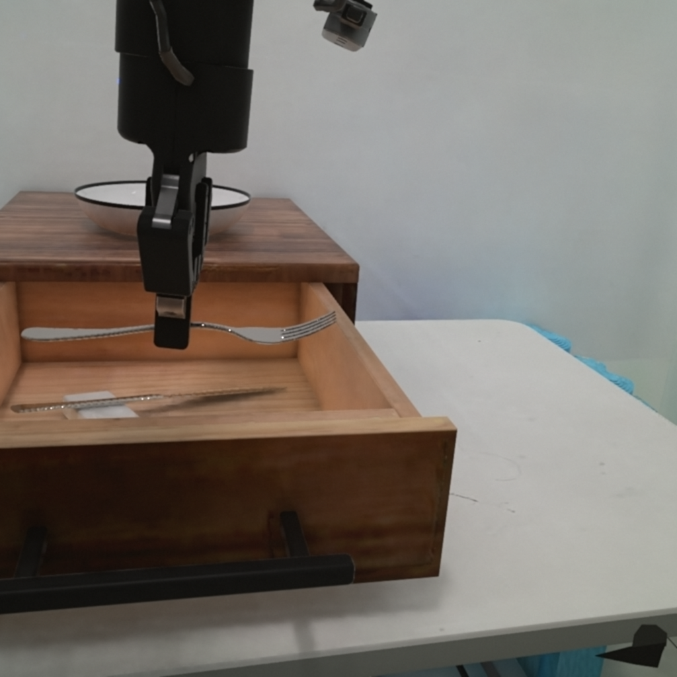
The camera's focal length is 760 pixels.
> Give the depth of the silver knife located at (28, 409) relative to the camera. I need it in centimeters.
It's roughly 53.9 cm from the lens.
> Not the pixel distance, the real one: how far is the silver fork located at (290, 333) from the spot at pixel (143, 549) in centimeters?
approx 16.5 cm
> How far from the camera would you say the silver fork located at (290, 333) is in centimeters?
Somewhere near 49.2 cm.
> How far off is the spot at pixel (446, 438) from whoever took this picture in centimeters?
Maybe 41.1 cm.
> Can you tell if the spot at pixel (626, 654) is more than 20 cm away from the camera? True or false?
true
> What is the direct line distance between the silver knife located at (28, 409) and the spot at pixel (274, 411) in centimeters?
I get 18.8 cm.
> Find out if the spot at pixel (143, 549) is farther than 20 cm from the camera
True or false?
true
